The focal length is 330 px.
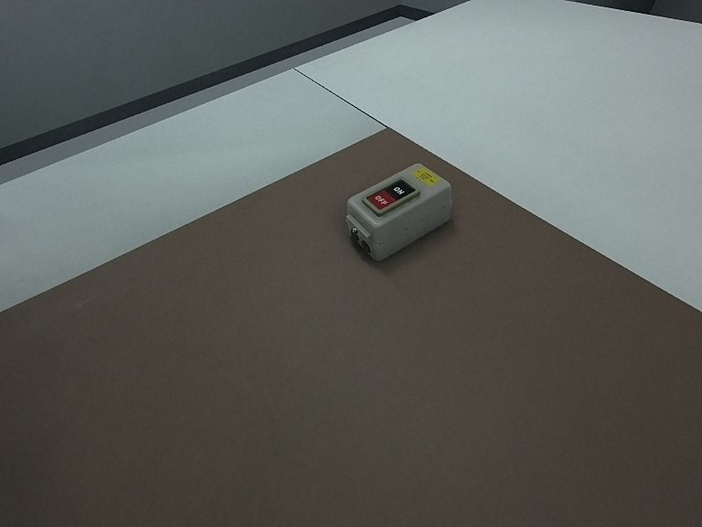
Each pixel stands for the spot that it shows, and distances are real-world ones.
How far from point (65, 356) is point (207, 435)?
18.2cm

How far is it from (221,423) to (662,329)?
36.2 cm

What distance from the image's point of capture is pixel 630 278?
0.301m

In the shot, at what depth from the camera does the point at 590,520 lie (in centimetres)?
20.6

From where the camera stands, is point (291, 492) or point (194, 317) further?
point (194, 317)

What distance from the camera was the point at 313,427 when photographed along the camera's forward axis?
25.9 cm

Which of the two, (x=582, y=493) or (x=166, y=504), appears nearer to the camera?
(x=582, y=493)

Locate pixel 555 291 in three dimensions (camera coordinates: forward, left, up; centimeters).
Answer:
(30.6, -18.7, -2.5)

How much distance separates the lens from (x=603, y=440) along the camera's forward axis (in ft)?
0.758

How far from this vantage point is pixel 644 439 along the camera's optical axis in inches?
9.00

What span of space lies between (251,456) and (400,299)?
0.587ft

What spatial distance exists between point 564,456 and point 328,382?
0.574ft

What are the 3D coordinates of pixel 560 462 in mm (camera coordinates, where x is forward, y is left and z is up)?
(226, -142, -134)

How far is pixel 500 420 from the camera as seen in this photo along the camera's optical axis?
0.247 metres

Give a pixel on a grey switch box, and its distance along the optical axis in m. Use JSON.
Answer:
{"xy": [388, 224], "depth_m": 0.324}

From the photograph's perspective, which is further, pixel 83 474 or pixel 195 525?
pixel 83 474

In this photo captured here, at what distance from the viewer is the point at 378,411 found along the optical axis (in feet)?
0.856

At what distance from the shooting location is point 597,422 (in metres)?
0.238
